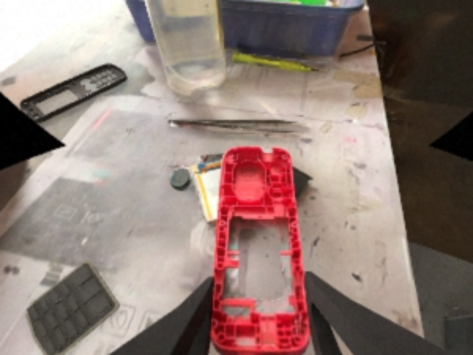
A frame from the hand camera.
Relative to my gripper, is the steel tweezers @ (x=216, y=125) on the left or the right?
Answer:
left
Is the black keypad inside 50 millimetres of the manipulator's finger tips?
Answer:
no
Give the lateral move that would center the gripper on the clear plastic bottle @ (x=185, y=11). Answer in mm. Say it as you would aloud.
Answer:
left by sixty-one millimetres
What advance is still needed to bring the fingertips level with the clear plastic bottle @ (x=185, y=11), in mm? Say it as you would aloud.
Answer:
one hundred fifty-three millimetres
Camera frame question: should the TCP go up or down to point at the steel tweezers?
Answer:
up
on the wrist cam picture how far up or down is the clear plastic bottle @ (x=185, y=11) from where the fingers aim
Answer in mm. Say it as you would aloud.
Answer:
up by one hundred sixty-four millimetres
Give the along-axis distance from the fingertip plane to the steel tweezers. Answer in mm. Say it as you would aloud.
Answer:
one hundred forty-five millimetres
